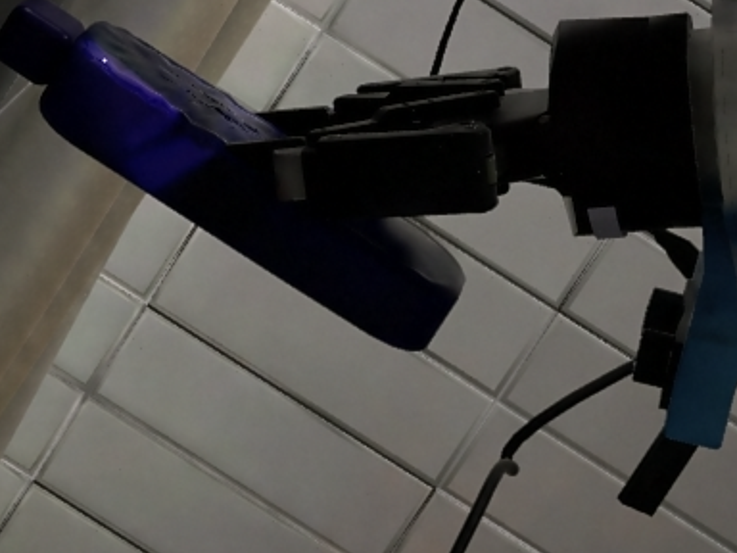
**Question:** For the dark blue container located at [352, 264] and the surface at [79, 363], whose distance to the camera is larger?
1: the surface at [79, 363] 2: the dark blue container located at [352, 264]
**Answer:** 1

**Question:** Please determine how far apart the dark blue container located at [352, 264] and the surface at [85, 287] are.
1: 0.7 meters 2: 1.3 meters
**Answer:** 1

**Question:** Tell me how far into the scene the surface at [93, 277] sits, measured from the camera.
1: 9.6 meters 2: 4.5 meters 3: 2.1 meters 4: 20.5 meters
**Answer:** 3

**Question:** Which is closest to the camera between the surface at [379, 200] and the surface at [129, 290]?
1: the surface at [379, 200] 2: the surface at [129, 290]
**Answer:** 1

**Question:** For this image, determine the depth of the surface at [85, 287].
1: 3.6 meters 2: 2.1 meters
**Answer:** 2

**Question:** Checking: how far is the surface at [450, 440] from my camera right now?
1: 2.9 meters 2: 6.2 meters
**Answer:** 1

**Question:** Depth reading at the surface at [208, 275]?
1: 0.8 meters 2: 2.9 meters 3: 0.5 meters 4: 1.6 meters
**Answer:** 2

